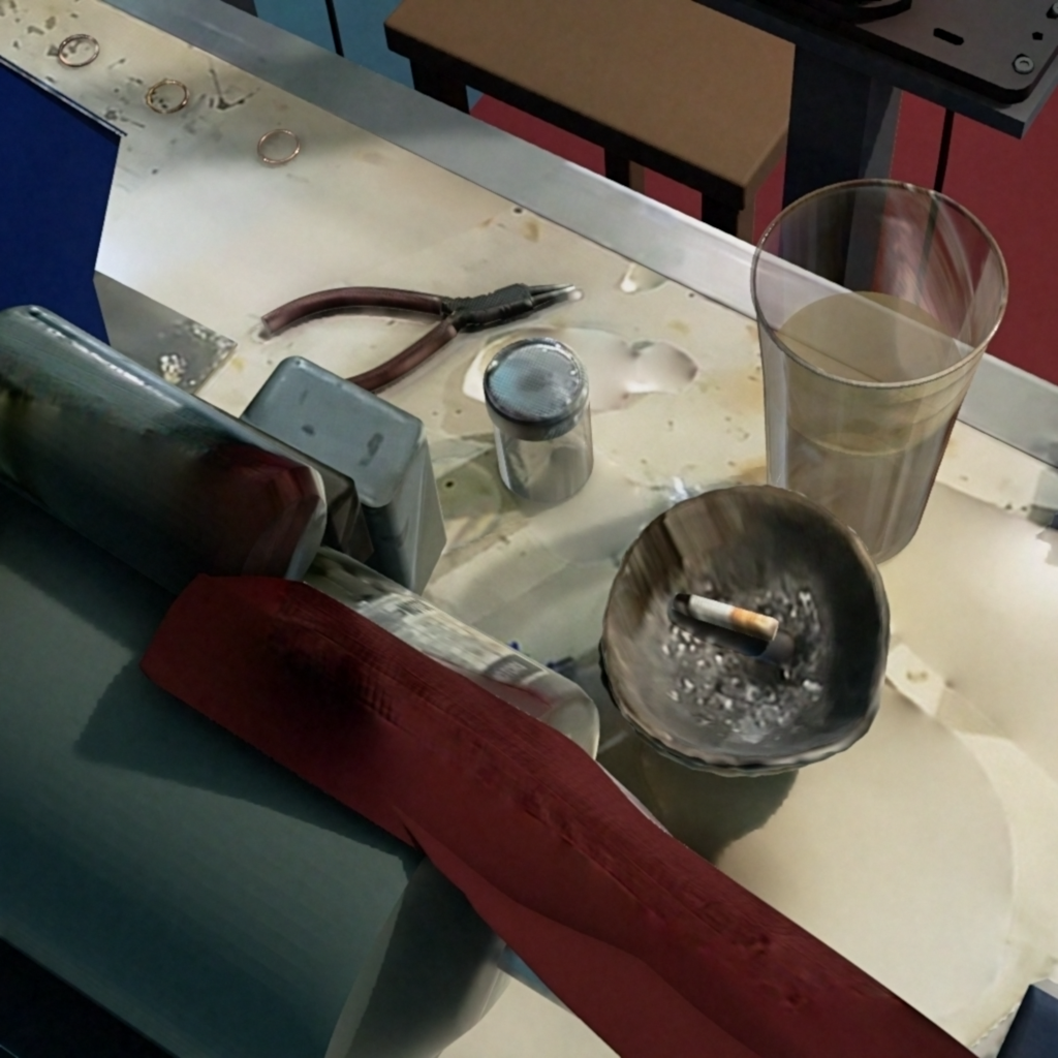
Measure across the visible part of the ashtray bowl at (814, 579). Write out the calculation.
Real span ≈ 10.0 cm
Edges: (605, 607), (889, 646)
Apparent span = sqrt((889 - 605)^2 + (646 - 607)^2) = 287 px
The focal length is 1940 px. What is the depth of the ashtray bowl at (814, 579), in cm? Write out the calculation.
Depth = focal length * real span / apparent span = 1940 * 10.0 / 287 = 67.6 cm
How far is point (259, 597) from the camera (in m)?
0.538
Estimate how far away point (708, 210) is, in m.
1.363
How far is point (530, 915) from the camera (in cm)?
51.6
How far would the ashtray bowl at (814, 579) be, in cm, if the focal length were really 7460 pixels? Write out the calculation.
Depth = focal length * real span / apparent span = 7460 * 10.0 / 287 = 259.9 cm
